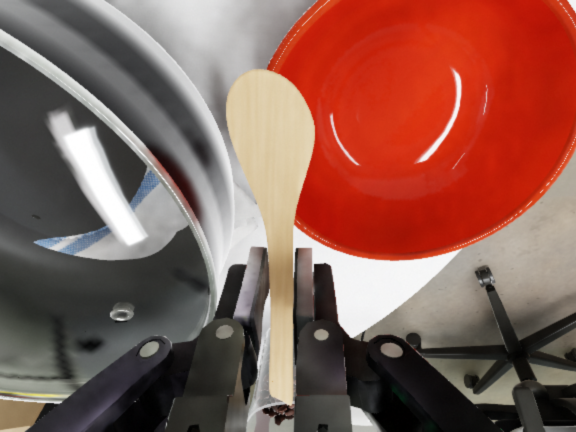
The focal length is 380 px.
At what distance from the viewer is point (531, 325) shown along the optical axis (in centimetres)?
142.7

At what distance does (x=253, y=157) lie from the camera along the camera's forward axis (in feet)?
0.419

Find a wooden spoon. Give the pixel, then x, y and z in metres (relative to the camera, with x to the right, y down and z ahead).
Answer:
(279,122), at (-0.003, -0.030, 0.125)

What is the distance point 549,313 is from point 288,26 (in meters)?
1.590

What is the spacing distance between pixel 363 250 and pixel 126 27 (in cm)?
17.0

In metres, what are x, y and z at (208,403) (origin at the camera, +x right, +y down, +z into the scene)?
(-0.017, 0.040, 0.083)

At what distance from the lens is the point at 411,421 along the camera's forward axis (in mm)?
102

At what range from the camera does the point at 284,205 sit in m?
0.132

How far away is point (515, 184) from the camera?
0.697 feet

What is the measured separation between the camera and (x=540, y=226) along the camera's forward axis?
3.737 ft

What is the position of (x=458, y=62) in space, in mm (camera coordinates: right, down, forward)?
(96, -86, 211)

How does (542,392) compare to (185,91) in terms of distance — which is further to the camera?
(542,392)

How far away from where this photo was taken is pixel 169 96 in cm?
17.2

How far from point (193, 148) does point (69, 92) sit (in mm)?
59

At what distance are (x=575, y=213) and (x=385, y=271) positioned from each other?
1.098 metres

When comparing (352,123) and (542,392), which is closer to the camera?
(352,123)

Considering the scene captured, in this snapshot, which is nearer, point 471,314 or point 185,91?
point 185,91

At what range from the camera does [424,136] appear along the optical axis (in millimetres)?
242
